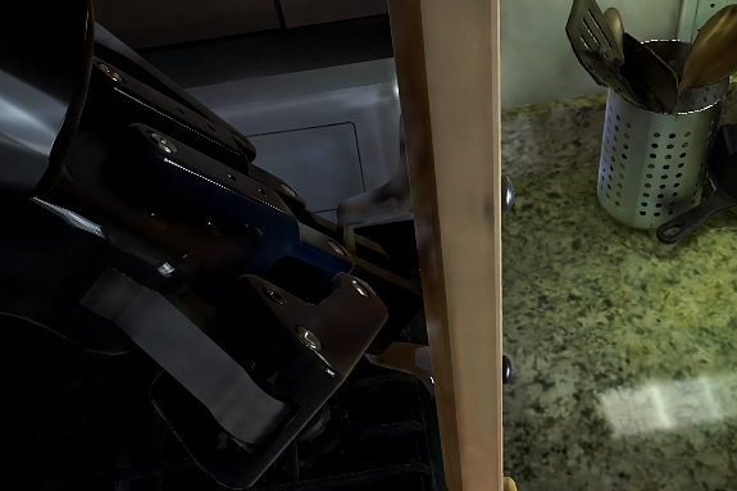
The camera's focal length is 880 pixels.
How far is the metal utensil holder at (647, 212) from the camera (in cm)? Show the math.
Actual size ≈ 11.5 cm
Edges: (602, 143), (709, 156)
Apparent size = sqrt((709 - 602)^2 + (156 - 143)^2) = 108 px
Depth = focal length * actual size / apparent size = 880 * 11.5 / 108 = 93.7 cm
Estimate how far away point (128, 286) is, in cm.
13.9
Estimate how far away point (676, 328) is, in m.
0.934
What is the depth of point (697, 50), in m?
0.941
